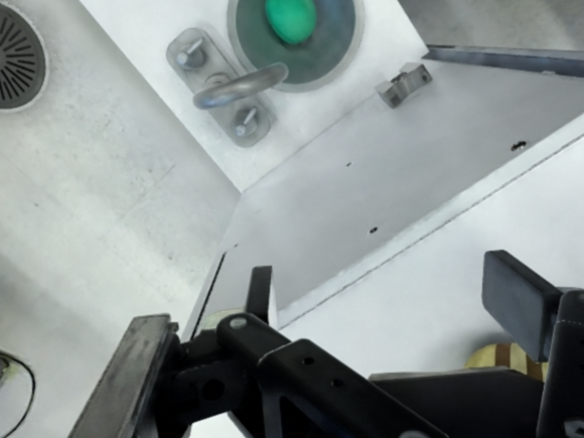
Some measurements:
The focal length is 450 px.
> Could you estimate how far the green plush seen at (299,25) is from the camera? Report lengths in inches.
21.6 in
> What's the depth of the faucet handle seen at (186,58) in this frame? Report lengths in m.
0.500 m
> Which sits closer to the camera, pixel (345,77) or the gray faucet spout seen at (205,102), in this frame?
the gray faucet spout seen at (205,102)
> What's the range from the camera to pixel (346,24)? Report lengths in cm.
56.7 cm
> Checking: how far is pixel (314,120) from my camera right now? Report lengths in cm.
58.7 cm
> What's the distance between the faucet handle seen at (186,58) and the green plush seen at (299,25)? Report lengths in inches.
5.8 in
